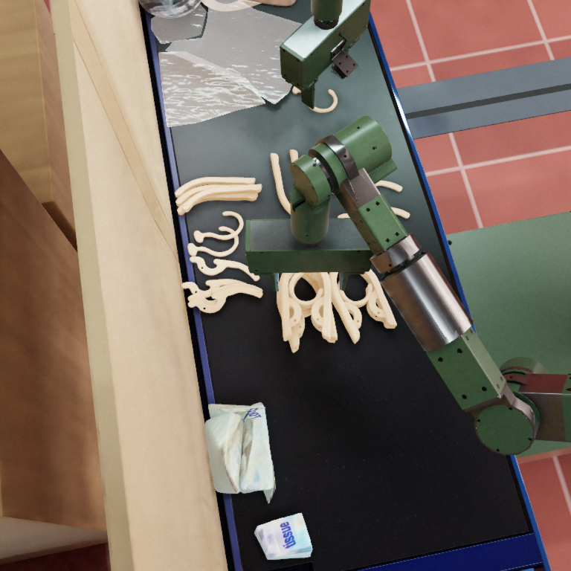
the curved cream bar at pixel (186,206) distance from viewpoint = 114.0cm
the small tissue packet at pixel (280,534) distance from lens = 96.8cm
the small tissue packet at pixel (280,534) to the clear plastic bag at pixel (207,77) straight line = 74.4cm
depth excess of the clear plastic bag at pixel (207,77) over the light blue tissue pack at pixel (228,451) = 27.2cm
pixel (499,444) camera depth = 77.6cm
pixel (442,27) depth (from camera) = 217.9cm
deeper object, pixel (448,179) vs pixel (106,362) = pixel (448,179)
